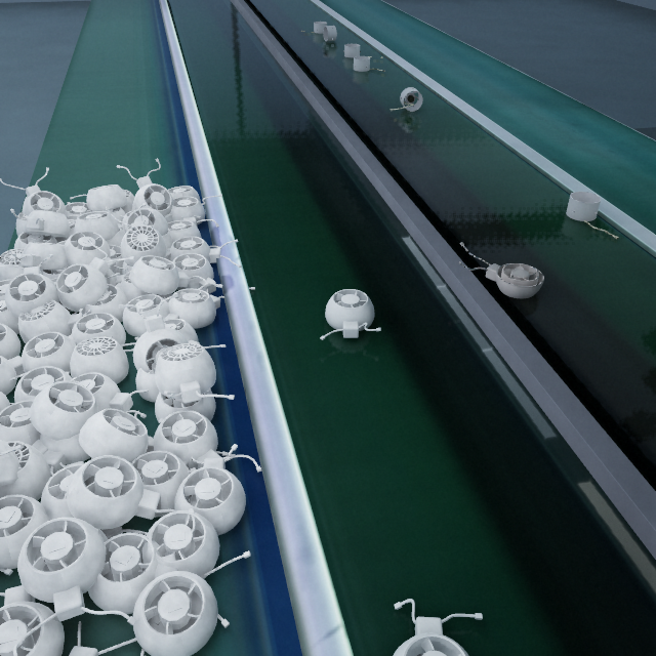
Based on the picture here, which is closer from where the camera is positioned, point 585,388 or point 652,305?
point 585,388

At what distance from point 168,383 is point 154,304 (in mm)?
202

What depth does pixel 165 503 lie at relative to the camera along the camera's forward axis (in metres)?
0.606

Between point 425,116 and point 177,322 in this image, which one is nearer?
point 177,322

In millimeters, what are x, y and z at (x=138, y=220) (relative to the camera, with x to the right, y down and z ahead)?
(-299, -170, 1016)

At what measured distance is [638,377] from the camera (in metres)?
0.750

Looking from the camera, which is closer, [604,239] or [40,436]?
[40,436]

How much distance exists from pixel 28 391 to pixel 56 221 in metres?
0.371

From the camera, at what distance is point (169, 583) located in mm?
529

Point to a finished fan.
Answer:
(427,643)

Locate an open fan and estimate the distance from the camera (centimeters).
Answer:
(515, 281), 87.7 centimeters

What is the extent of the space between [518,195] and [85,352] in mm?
815

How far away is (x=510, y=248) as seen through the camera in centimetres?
101.3

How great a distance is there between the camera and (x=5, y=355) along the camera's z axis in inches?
31.41

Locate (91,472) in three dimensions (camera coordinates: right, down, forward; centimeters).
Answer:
(-21.4, 13.1, 58.2)

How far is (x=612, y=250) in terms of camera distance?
101.0 centimetres

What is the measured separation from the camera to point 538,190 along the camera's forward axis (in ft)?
3.958

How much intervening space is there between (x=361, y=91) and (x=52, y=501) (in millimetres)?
1463

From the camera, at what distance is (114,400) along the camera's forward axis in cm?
71.7
